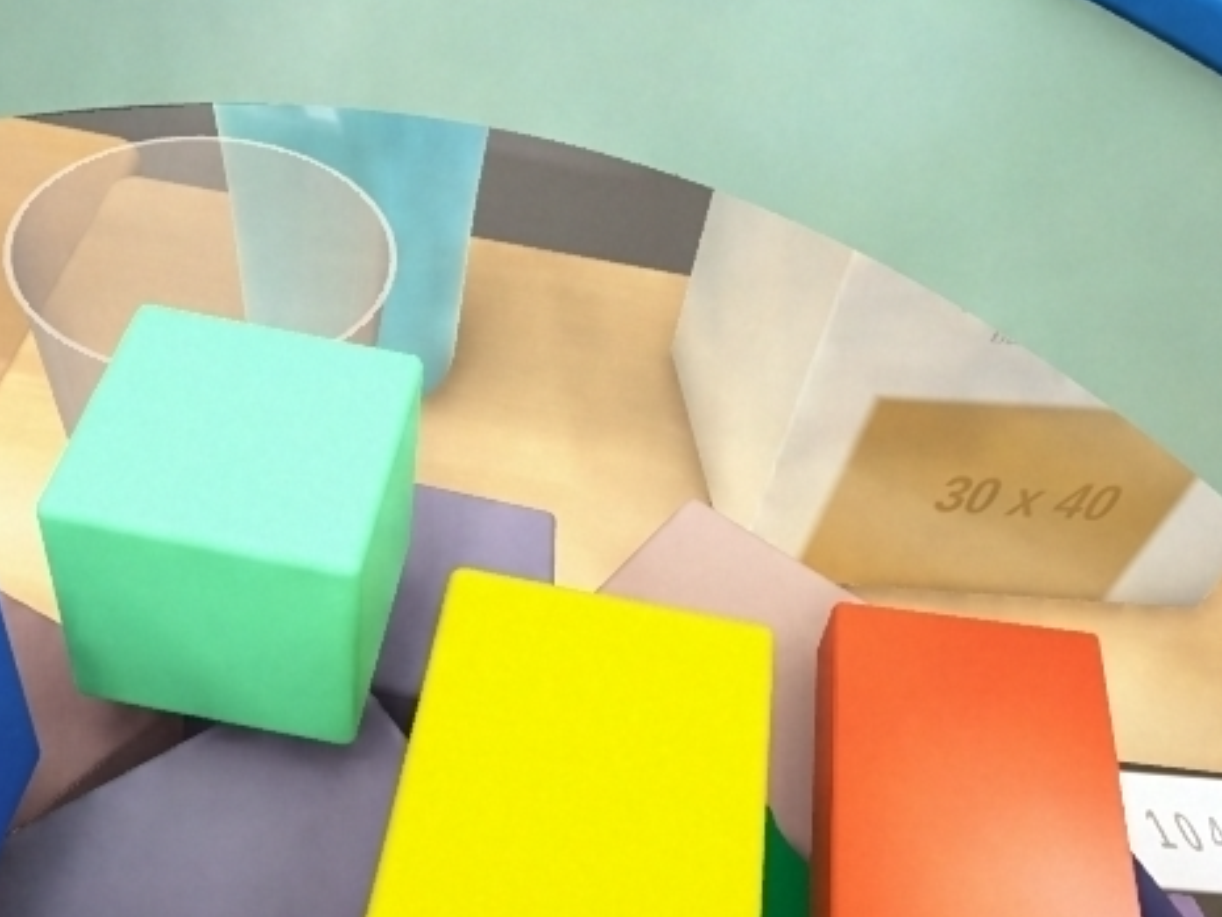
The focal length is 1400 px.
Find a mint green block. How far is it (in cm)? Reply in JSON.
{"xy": [229, 503], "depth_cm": 14.5}
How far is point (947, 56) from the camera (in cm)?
18.7
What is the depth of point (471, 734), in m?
0.130
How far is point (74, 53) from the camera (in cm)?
19.0
